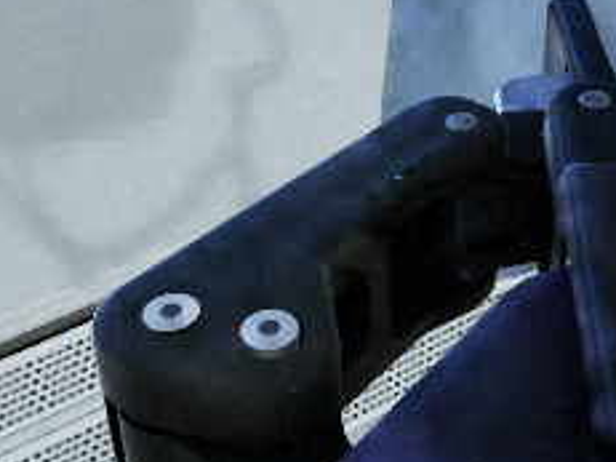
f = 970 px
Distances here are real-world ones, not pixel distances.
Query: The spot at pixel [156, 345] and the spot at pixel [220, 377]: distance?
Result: 0.7 centimeters
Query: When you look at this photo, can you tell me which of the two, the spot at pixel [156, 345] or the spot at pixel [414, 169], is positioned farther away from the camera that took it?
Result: the spot at pixel [414, 169]
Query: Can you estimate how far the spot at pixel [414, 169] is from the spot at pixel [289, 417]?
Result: 3.7 centimeters
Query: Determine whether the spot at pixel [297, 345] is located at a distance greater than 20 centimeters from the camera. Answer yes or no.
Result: no
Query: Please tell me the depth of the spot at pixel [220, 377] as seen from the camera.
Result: 8.9 centimeters
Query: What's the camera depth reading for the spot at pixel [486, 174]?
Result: 11.9 centimeters
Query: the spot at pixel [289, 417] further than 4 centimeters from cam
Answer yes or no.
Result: yes
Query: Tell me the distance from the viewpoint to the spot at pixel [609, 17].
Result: 13.3 centimeters
